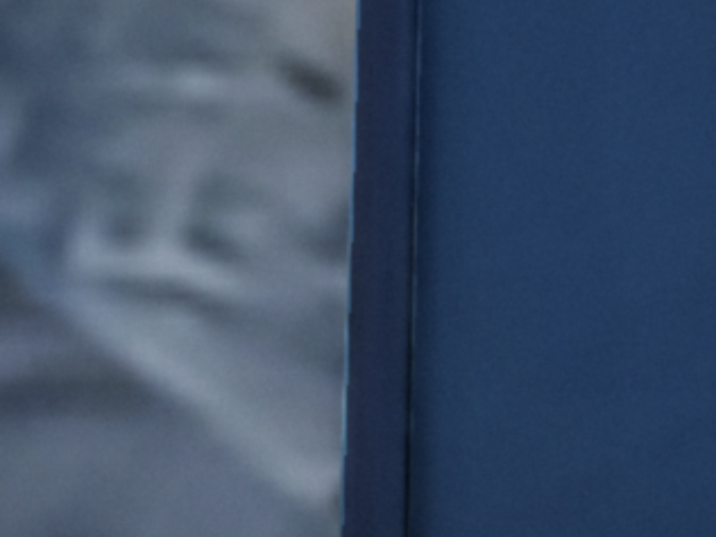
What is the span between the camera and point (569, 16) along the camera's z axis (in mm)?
94

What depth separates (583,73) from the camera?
92mm

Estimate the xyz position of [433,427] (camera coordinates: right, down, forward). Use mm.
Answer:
(4, 8, 85)

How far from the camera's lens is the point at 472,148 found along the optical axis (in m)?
0.091

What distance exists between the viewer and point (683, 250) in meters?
0.088

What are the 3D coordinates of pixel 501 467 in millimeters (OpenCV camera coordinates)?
(7, 10, 84)

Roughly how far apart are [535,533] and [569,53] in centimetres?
2.7

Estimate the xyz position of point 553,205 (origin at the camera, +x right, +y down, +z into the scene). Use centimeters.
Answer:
(1.0, -0.3, 9.0)

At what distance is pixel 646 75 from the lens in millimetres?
92

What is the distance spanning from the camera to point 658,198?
89 mm

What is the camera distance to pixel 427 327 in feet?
0.287

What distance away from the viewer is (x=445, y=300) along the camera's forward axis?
0.088 metres

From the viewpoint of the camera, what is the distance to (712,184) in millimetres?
90

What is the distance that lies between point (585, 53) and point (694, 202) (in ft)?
0.034
